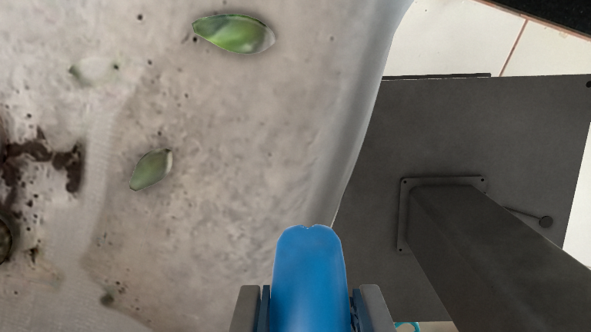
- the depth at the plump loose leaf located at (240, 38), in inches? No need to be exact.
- 6 inches
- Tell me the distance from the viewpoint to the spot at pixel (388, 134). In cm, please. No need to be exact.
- 70 centimetres
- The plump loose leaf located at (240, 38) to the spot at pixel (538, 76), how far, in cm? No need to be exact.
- 72 centimetres
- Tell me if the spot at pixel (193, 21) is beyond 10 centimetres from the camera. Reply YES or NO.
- YES
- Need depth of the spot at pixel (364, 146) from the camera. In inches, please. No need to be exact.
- 28 inches
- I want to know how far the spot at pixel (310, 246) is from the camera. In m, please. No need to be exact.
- 0.09 metres
